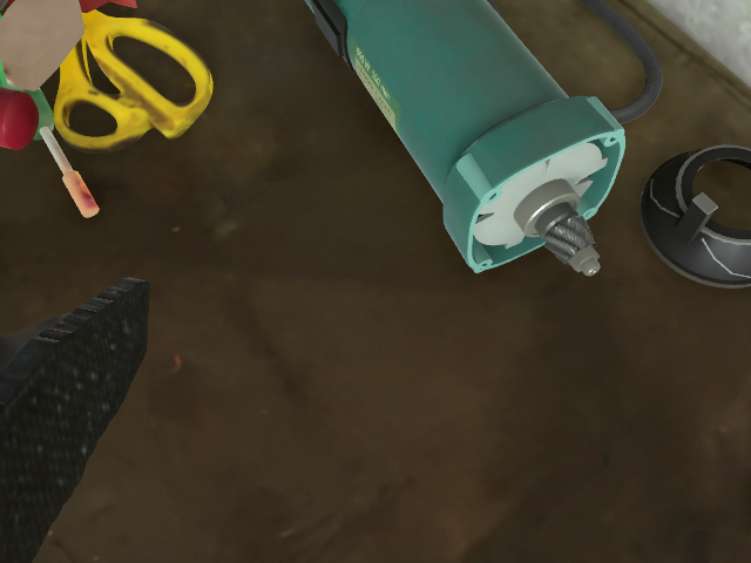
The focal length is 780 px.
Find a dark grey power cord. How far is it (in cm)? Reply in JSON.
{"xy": [607, 12], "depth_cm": 39.4}
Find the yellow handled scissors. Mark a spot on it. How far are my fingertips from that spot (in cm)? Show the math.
Where the fingertips would meet: pixel (456, 285), depth ≈ 13.4 cm
Yellow handled scissors: pixel (142, 114), depth ≈ 37.9 cm
Forward = object depth - fingertip depth = 37.9 - 13.4 = 24.5 cm
Right of the fingertips ≈ -12.7 cm
Down from the fingertips ≈ -8.2 cm
Distance = √(forward² + right² + down²) = √(24.5² + (-12.7)² + (-8.2)²) = 28.8 cm
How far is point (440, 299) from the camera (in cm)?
33.9
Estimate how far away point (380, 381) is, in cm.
32.4
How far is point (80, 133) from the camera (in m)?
0.385
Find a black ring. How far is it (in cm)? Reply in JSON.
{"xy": [696, 239], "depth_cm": 32.6}
